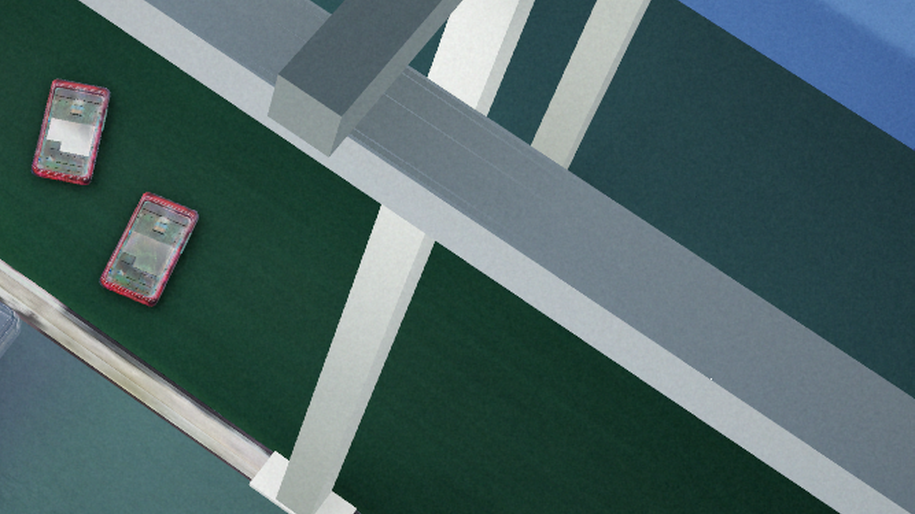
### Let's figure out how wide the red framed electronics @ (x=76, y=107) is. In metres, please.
about 0.06 metres

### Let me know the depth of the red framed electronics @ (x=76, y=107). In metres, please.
about 2.29 metres

